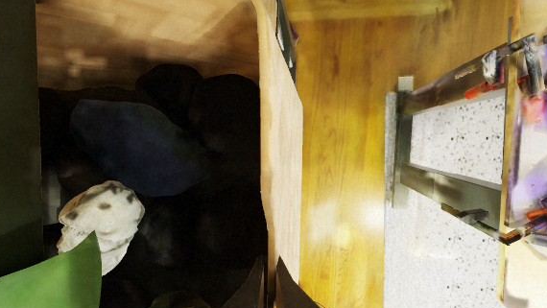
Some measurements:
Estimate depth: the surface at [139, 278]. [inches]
11.2 in.

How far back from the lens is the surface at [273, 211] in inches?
4.8 in.

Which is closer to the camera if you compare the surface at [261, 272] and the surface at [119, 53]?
The surface at [261, 272].

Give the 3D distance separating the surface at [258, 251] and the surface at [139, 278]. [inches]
7.0 in.

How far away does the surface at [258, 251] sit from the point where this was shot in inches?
7.7 in.

